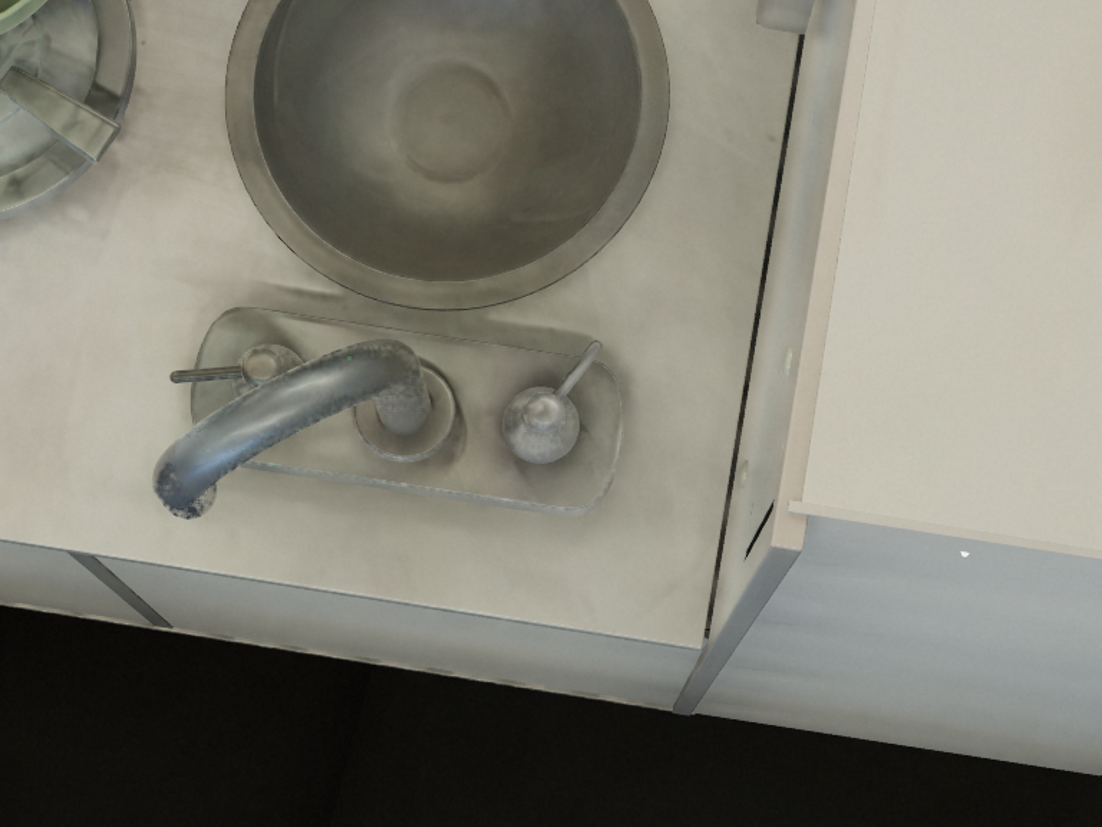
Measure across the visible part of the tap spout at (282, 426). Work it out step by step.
Physical span ≈ 9.7 cm
Endpoints: (152, 478), (423, 372)
Apparent span = sqrt((423 - 152)^2 + (478 - 372)^2) = 291 px
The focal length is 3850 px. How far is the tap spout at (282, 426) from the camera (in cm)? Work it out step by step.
Depth = focal length * physical span / apparent span = 3850 * 9.7 / 291 = 128.3 cm
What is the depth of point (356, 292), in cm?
142.5
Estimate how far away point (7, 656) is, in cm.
184.1
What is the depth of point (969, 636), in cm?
127.0
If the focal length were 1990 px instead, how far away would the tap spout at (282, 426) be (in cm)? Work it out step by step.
Depth = focal length * physical span / apparent span = 1990 * 9.7 / 291 = 66.3 cm
